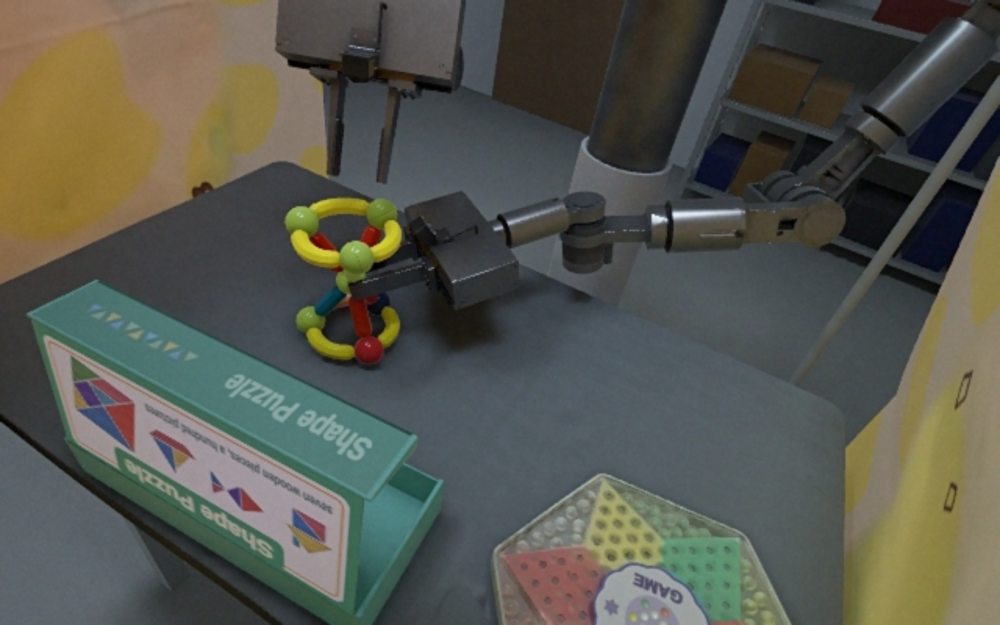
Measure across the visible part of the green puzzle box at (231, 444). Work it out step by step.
Physical span ≈ 33.8 cm
Endpoints: (33, 325), (413, 554)
Span in pixels = √((413 - 33)² + (554 - 325)²) = 444 px
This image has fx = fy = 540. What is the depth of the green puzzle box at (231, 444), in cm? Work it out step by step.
Distance from the camera = focal length · physical span / span in pixels = 540 · 33.8 / 444 = 41.1 cm
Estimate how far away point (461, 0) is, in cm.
49.5
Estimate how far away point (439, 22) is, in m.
0.497
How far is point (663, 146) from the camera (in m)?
0.858
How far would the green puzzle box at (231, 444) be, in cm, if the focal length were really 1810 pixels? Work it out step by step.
Distance from the camera = focal length · physical span / span in pixels = 1810 · 33.8 / 444 = 137.8 cm
